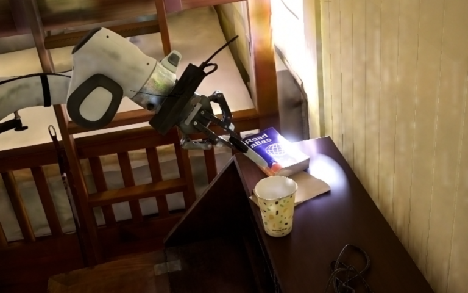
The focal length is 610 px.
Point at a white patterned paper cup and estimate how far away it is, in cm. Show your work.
Location: (278, 221)
Opposite edges: (269, 234), (277, 175)
Size in the image = √((277 - 269)² + (234 - 175)²) = 60 px
Actual size ≈ 13.0 cm
Distance from the camera = focal length · actual size / size in the image = 610 · 13.0 / 60 = 132.2 cm
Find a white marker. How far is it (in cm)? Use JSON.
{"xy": [255, 156], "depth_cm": 126.3}
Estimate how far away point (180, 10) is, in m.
1.90
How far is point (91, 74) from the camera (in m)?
1.08
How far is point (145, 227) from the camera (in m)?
2.29
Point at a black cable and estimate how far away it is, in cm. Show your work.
Location: (342, 289)
Opposite edges: (329, 268), (367, 268)
Size in the image = 367 - 329 = 38 px
Actual size ≈ 7.6 cm
Distance from the camera = focal length · actual size / size in the image = 610 · 7.6 / 38 = 122.0 cm
